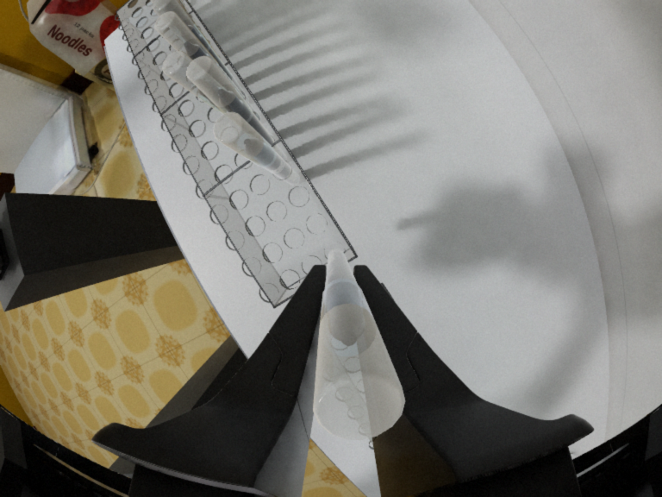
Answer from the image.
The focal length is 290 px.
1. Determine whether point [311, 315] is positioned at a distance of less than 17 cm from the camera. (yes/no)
yes
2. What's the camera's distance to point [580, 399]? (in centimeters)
approx. 22.5 cm
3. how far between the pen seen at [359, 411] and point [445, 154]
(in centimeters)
approx. 21.4 cm
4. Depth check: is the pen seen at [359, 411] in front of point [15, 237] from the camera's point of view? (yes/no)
yes
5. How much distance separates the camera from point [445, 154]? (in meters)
approx. 0.200 m
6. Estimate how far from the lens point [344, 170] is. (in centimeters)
approx. 20.4 cm
